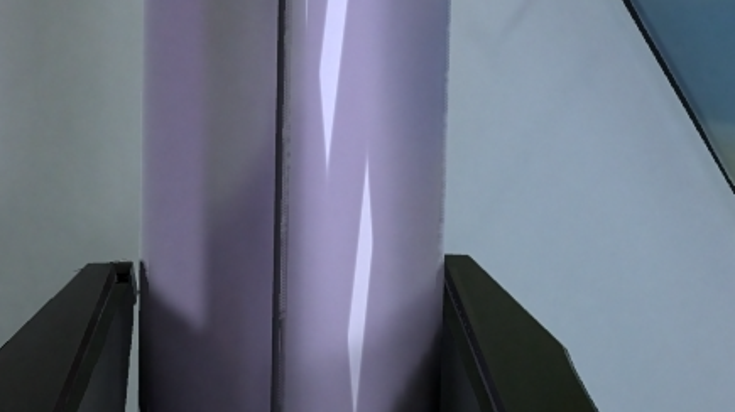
finger-to-pixel (654, 276) gap:
22.7 centimetres.
